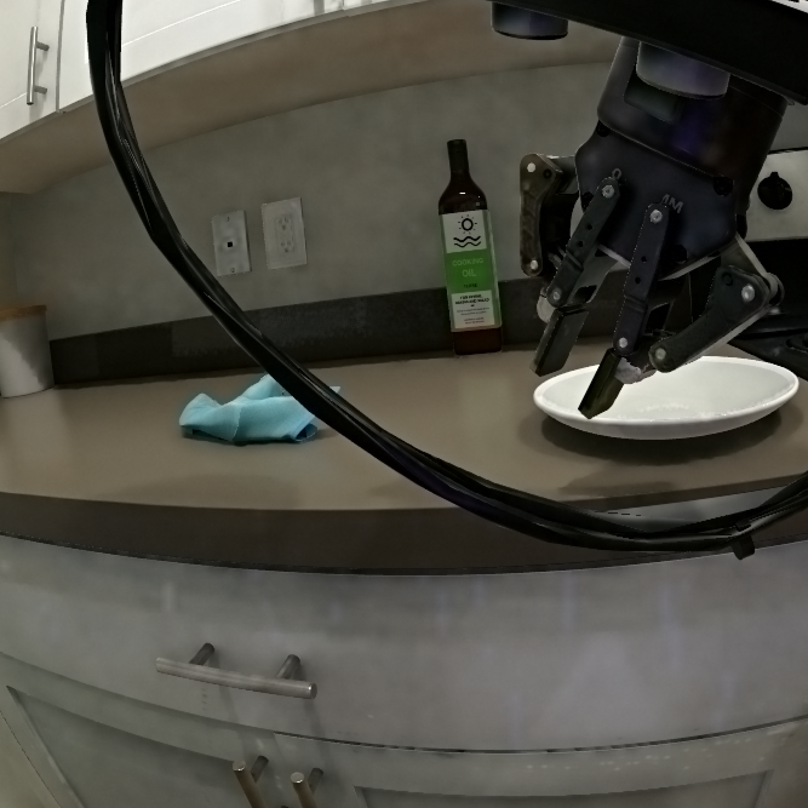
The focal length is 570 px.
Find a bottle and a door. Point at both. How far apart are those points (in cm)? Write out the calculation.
Bottle: at (458, 218), depth ≈ 81.2 cm
Door: at (13, 30), depth ≈ 65.2 cm
Offset in the image plane ≈ 81.3 cm
Depth offset = 81.2 - 65.2 = 16.0 cm
Total distance = √(offset in the image plane² + depth offset²) = √(81.3² + 16.0²) = 82.9 cm
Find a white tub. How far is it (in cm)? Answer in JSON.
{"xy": [17, 362], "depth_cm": 94.8}
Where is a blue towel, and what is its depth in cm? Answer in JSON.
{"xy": [282, 414], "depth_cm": 46.4}
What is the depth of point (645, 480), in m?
0.301
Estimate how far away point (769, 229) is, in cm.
71.4
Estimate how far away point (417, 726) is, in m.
0.344
